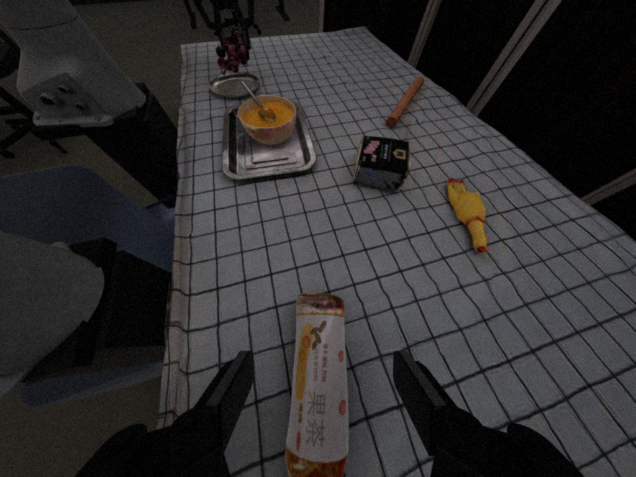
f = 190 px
The z-distance from the camera to the surface at x=618, y=373 is 9.0 inches.
A straight line from the yellow rubber chicken at x=473, y=213 to the surface at x=422, y=259 would be 4.6 inches long.
The yellow rubber chicken at x=473, y=213 sits 12.0 inches from the camera.
